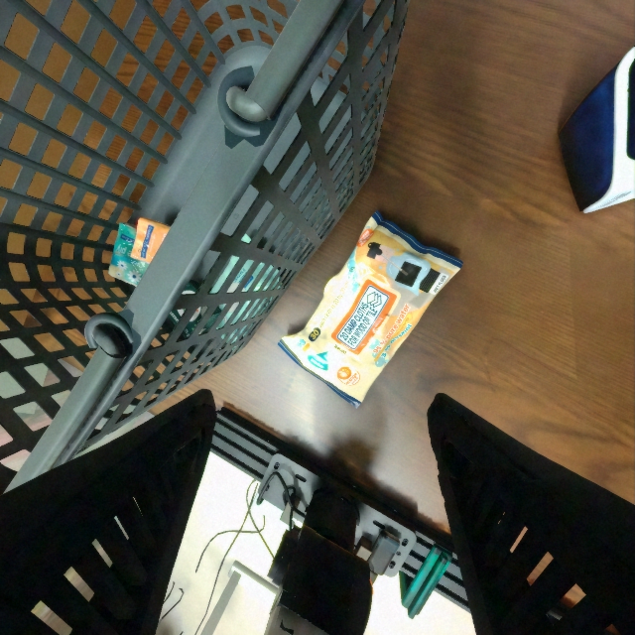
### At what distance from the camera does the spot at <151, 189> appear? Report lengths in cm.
36.4 cm.

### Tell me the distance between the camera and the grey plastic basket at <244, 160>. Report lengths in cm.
9.0 cm.

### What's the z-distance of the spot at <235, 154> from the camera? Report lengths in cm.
9.1 cm.

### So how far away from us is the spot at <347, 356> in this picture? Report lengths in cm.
32.6 cm.

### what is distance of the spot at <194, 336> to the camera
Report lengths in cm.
18.2 cm.

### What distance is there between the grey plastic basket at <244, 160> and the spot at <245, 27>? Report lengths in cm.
34.8 cm.

